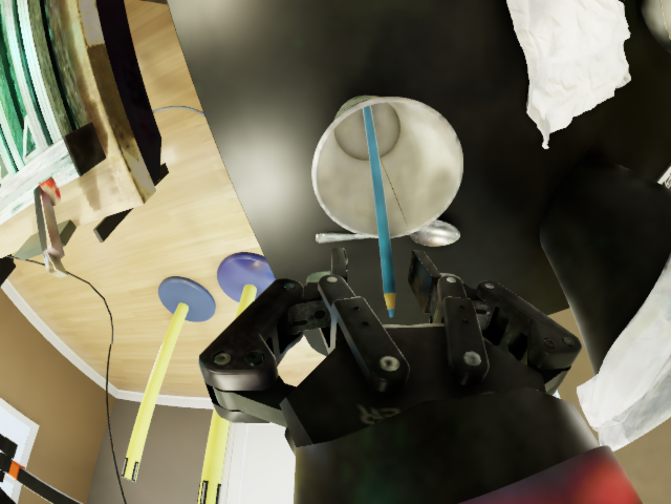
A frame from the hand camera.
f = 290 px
The distance from the camera to the crumpled white napkin located at (560, 62) is 18.2 cm.
Looking at the pencil located at (387, 278) and point (363, 320), what sits nearer the lens is point (363, 320).
Measured from the camera, the farther of point (605, 328) and point (211, 179) is point (211, 179).
Of point (324, 294) and point (412, 338), the more remote from the camera is point (324, 294).
